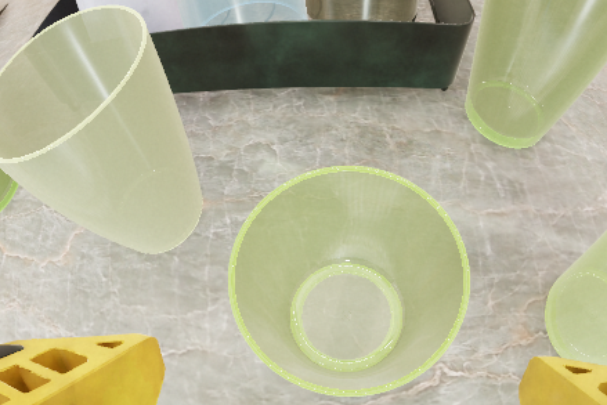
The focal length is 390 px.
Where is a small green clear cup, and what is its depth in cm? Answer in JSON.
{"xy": [342, 284], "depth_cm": 18.3}
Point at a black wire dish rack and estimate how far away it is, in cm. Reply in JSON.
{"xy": [369, 40], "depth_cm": 19.2}
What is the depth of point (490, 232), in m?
0.204
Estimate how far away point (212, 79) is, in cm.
21.2
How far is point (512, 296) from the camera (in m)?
0.186
